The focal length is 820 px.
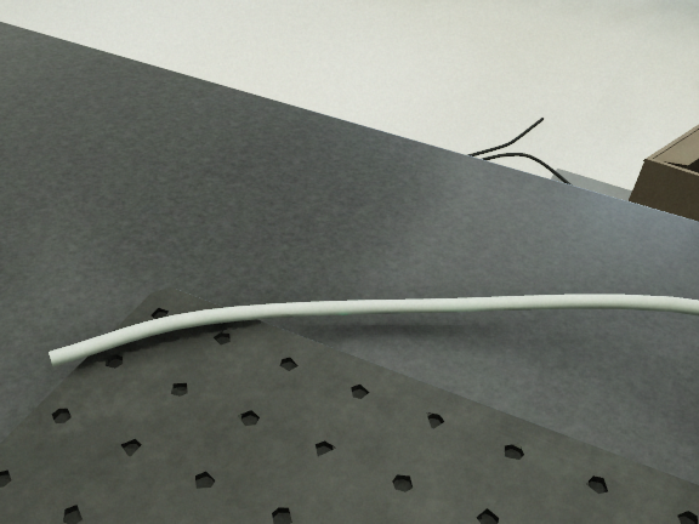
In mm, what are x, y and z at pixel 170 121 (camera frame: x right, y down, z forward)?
(-88, -69, 402)

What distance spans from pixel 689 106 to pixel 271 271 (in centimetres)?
185.4

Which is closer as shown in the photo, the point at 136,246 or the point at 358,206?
the point at 136,246

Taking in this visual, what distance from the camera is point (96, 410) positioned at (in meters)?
0.246

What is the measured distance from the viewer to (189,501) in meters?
0.224

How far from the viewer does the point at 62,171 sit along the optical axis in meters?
0.365

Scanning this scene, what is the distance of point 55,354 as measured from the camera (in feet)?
0.832

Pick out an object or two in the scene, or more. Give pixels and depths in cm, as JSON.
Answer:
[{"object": "cable", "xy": [237, 313], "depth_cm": 27.4}]

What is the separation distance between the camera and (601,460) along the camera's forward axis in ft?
0.793

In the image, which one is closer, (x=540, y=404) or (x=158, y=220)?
(x=540, y=404)

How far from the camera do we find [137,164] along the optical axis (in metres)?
0.372

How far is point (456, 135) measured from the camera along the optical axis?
1780 mm

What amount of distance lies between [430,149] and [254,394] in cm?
18.3

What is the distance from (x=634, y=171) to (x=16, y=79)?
4.886ft

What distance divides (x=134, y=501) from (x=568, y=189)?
9.45 inches

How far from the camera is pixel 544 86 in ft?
6.478

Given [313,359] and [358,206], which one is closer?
[313,359]

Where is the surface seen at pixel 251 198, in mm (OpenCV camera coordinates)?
(-43, -28, 356)
